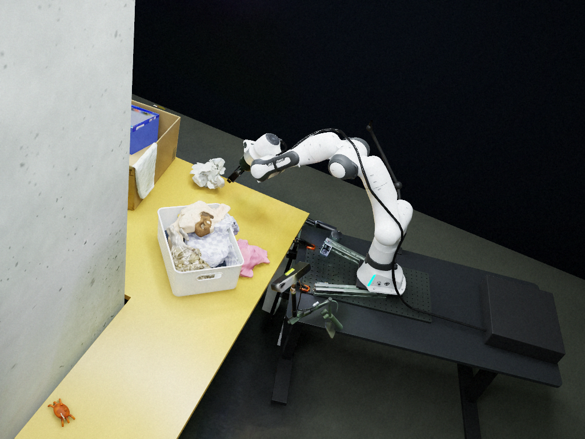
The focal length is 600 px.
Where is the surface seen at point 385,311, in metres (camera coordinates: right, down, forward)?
(0.407, 0.405, 2.622)

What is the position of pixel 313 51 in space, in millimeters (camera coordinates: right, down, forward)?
(139, -1118, 3985)

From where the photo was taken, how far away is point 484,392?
10.949ft

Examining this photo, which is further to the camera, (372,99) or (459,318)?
(372,99)

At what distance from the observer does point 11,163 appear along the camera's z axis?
1.352 meters

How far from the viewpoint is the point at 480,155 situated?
3981 millimetres

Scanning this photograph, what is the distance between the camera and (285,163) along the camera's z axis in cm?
247.9

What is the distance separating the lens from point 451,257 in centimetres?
412.0

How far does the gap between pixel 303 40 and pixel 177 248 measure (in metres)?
2.076

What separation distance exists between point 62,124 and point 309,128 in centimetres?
297.8

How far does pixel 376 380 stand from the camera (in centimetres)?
324.4

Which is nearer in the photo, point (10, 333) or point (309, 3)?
point (10, 333)

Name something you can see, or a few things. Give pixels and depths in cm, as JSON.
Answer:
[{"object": "control box", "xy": [508, 316], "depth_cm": 265.6}, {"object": "white towel", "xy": [208, 176], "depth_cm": 291.0}, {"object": "white basket", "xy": [179, 280], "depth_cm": 237.7}, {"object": "small orange toy", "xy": [59, 408], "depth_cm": 197.7}, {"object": "brown cardboard box", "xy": [163, 146], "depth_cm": 284.8}]

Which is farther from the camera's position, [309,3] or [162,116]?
[309,3]

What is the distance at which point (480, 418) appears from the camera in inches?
126.27

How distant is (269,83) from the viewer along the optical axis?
4248mm

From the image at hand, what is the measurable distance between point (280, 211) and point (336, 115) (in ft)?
4.760

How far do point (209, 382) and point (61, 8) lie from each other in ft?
4.601
